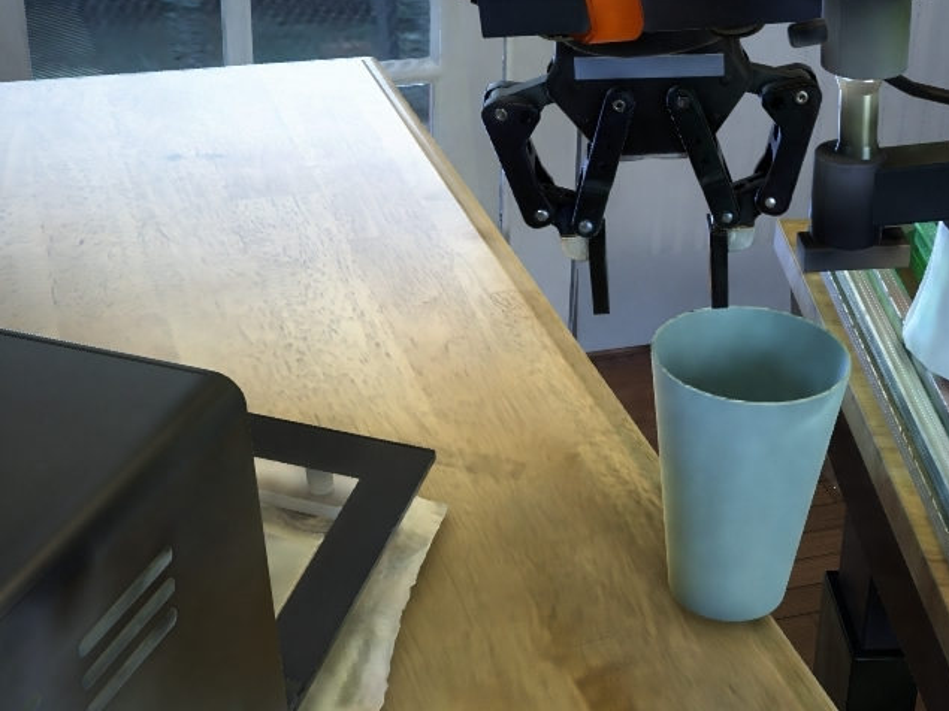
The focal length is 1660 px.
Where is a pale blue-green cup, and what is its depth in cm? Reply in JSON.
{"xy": [752, 395], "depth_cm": 79.1}
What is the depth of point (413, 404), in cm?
93.5
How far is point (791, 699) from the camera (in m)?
0.73
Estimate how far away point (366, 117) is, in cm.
132.4
